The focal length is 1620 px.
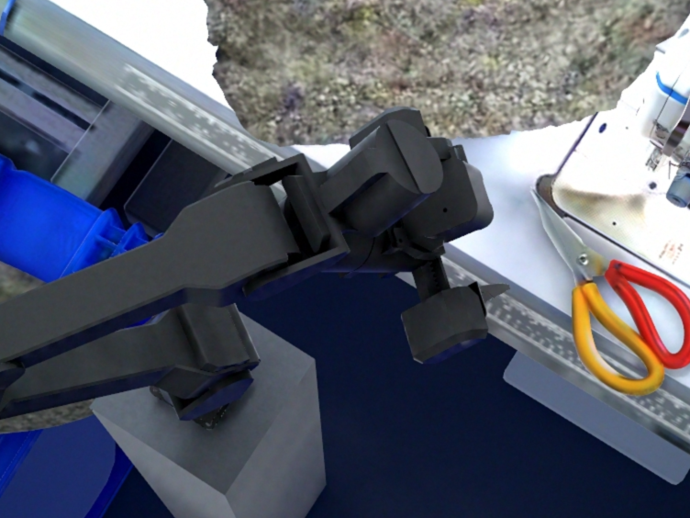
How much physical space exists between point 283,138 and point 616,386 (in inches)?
14.45

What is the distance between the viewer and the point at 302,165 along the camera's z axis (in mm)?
1088

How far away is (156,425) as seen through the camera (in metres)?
1.387

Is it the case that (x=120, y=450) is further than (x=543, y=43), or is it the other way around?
(x=120, y=450)

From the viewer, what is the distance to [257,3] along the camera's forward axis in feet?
4.901

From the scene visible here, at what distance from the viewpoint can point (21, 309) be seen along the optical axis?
1.044m

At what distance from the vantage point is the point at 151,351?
1220mm

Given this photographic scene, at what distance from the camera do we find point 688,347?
1389 millimetres

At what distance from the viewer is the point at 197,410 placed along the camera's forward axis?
1288 mm

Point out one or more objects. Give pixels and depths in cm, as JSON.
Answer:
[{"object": "blue-grey knob", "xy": [682, 184], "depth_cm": 130.4}]

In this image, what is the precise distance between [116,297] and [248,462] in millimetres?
373

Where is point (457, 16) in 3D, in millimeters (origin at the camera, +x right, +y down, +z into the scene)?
(103, -222, 1489)

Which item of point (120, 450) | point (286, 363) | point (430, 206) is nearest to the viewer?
point (430, 206)

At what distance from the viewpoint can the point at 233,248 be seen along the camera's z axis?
105.6 cm

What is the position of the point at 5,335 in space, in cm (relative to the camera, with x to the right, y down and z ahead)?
(-21.7, 4.9, 103.8)

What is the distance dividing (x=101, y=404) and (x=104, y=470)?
0.664 meters

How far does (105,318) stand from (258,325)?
0.375 metres

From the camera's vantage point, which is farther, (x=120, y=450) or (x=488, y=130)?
(x=120, y=450)
